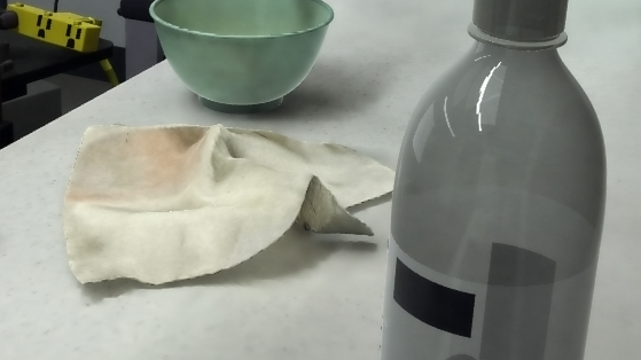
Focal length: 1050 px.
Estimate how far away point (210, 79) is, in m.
0.91
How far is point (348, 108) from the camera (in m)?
0.99
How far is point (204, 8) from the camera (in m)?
1.02
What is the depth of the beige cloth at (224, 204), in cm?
77.5
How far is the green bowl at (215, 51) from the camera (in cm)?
92.4
